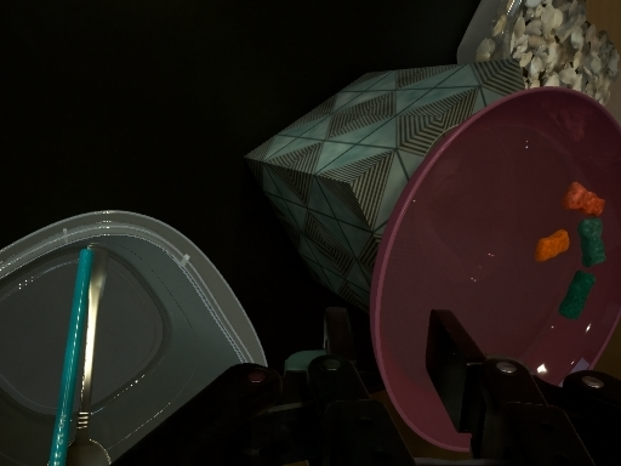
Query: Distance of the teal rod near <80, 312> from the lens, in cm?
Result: 27.1
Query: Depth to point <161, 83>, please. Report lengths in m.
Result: 0.293
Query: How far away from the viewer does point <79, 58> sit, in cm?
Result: 27.1
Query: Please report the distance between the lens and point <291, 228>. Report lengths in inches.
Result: 13.3
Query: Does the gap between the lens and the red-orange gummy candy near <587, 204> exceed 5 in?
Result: Yep
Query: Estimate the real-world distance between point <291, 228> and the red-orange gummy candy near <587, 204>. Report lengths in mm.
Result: 178
